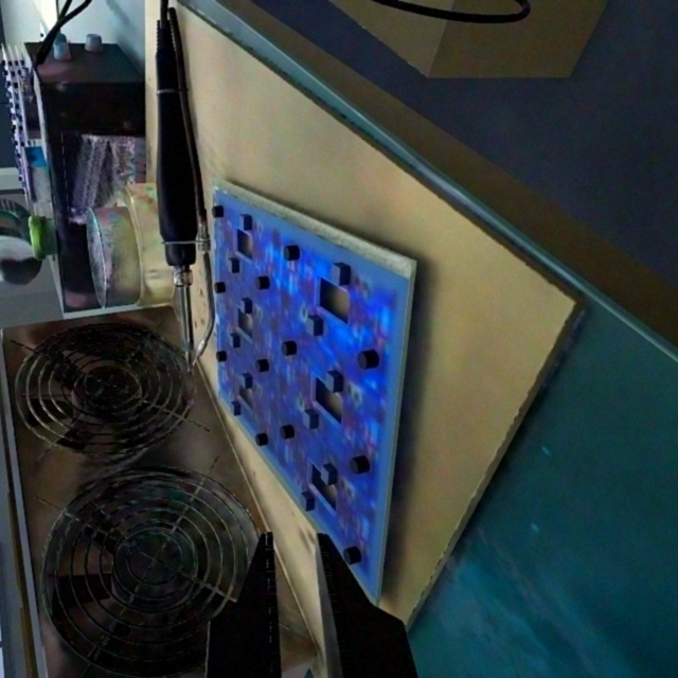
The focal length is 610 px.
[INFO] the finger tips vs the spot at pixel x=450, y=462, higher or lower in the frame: lower
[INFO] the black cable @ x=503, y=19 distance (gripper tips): 30.1cm
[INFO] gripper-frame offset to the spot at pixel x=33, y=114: left 17.2cm, up 8.4cm, forward 35.4cm
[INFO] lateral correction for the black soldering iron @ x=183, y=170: left 4.8cm
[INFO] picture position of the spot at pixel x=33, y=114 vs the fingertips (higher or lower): higher
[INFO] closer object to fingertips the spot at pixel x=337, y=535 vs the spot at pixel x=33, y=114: the spot at pixel x=337, y=535
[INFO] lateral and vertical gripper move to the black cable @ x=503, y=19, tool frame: right 12.3cm, up 13.7cm
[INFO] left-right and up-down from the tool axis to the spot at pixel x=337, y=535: right 2.2cm, down 5.4cm
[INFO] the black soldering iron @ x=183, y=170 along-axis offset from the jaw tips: 22.6cm
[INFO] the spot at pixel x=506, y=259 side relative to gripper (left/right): right
